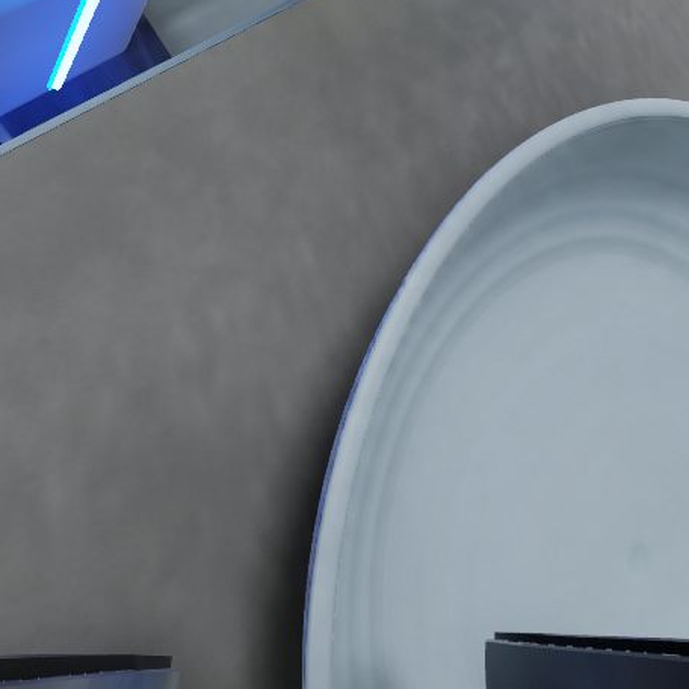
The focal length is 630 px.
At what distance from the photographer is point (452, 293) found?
120mm

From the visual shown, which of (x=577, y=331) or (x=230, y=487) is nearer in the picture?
(x=230, y=487)

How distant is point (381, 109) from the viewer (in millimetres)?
126

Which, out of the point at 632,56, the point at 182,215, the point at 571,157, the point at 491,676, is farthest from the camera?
the point at 632,56

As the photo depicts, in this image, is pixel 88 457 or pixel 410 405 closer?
pixel 88 457

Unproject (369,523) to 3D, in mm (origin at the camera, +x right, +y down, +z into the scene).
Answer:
(4, 31, 109)

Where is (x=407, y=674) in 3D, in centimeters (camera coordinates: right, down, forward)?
(1.1, 6.0, 11.3)

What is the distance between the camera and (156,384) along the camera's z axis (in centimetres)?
9.8

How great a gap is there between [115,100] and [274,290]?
39mm

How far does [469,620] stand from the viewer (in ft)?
0.40

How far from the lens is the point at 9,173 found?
0.297 ft

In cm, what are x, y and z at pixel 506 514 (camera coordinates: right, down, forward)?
(3.3, 3.5, 12.8)

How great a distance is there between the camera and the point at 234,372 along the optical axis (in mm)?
105

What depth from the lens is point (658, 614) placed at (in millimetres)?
149

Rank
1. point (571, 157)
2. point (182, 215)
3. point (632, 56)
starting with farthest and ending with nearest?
point (632, 56) → point (571, 157) → point (182, 215)

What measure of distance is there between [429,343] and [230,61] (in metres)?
0.06

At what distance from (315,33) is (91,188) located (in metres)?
0.05

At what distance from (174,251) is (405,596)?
7.3 centimetres

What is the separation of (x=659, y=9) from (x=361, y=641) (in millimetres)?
182

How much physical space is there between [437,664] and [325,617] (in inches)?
1.91

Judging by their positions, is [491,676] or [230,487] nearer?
[491,676]

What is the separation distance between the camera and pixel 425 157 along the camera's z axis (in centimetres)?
13.0

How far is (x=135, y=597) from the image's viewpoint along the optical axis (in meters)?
0.09
